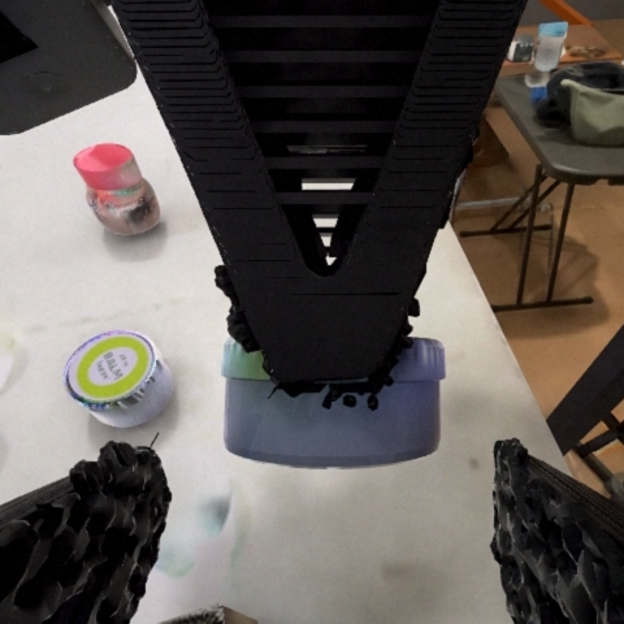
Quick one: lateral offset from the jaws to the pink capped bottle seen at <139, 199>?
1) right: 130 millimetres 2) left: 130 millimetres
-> 2
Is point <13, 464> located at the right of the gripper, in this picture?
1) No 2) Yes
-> 1
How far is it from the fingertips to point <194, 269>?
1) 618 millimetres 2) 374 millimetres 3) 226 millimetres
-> 3
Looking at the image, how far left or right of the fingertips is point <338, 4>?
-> Right: 3 millimetres
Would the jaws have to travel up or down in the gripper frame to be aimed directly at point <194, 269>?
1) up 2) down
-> 2
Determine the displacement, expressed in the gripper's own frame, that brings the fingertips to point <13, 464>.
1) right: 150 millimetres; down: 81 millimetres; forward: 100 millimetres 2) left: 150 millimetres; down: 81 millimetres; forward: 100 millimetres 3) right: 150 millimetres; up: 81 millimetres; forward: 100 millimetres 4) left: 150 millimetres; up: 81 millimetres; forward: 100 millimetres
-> 2
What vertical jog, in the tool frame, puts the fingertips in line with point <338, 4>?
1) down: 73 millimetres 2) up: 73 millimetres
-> 2
